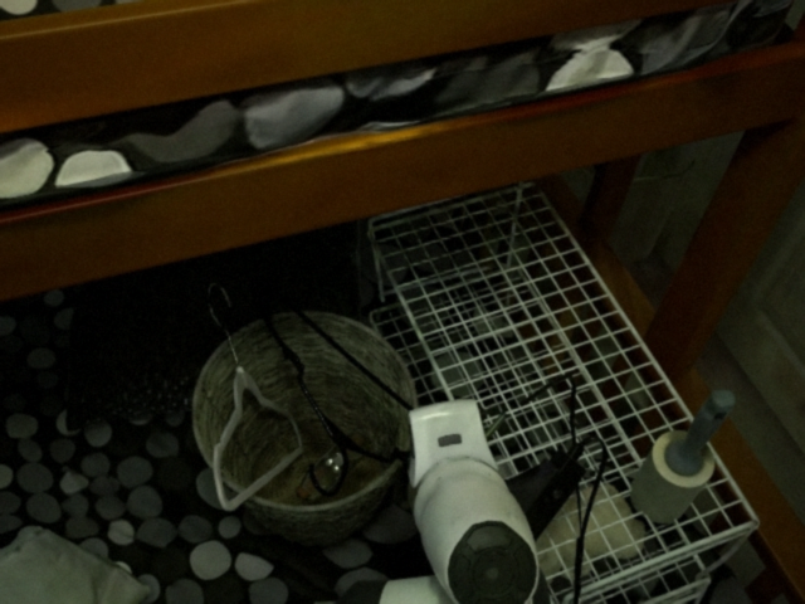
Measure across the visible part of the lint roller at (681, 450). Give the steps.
Real span ≈ 6.1 cm
Edge pixels: (659, 437), (714, 470)
Span in pixels = √((714 − 659)² + (470 − 437)²) = 64 px
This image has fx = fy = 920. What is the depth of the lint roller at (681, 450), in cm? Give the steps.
Distance = focal length × real span ÷ span in pixels = 920 × 6.1 ÷ 64 = 87.7 cm
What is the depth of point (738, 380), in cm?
251.7
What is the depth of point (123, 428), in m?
1.384
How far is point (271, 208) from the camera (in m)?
0.790
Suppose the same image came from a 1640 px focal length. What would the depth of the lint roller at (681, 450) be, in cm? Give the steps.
Distance = focal length × real span ÷ span in pixels = 1640 × 6.1 ÷ 64 = 156.3 cm
